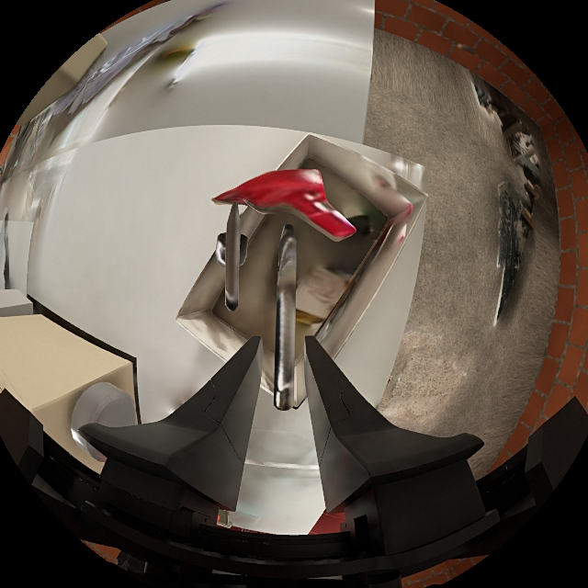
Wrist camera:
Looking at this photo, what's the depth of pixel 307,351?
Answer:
3.3 inches.
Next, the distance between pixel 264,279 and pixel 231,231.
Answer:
2.2 inches.
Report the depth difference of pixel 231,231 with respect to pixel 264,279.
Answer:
-2.1 inches.
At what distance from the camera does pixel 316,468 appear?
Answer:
6.0 inches.
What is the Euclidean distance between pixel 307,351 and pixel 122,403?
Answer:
6.1 inches.
